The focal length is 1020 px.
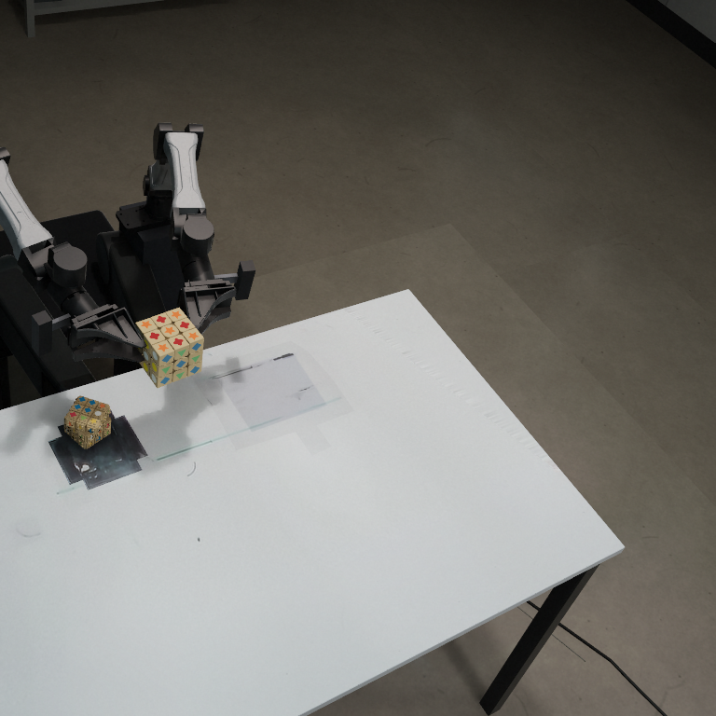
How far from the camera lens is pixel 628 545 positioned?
2.923 metres

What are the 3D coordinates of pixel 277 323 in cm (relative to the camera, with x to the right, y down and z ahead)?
(-25.8, -10.9, 325.3)

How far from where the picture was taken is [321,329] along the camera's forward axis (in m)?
2.193

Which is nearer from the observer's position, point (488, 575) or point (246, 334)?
point (488, 575)

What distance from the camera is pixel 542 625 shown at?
2.174m

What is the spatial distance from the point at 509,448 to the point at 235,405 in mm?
561

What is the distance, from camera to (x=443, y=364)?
2195mm

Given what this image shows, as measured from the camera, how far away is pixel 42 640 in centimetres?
159.9

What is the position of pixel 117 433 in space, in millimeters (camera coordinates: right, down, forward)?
(-448, 142, 1898)

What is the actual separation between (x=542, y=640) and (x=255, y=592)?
776 millimetres

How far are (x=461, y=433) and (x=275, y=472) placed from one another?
403 mm

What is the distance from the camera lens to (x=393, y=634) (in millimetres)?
1728

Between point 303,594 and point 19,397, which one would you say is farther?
point 19,397

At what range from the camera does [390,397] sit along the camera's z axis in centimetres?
209.8

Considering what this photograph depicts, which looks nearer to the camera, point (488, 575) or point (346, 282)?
point (488, 575)

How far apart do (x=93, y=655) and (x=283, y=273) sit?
1.979 meters

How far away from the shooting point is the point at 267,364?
2.091 m
